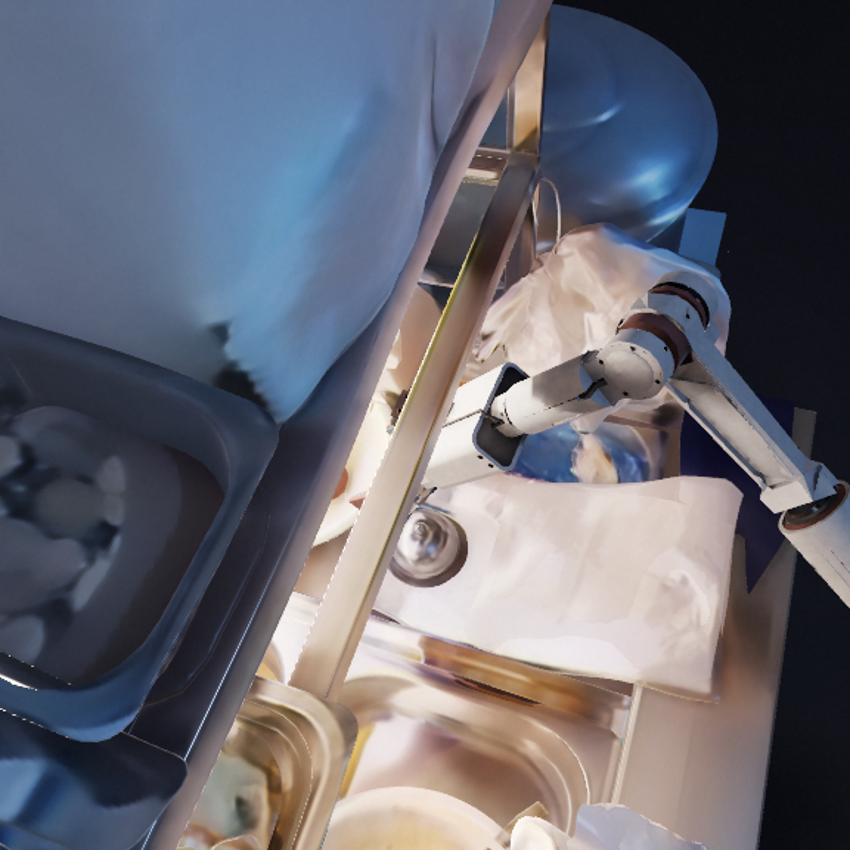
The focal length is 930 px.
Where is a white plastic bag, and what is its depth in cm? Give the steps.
Position in the image: (592, 562)
Endpoints: (492, 548), (725, 584)
Size in the image = √((725 - 492)² + (584 - 548)²) = 236 px
Real size ≈ 21.2 cm
Depth = focal length × real size / size in the image = 930 × 21.2 / 236 = 83.5 cm
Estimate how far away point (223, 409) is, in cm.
35.5
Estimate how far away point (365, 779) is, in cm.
82.1
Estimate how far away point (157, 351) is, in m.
0.363
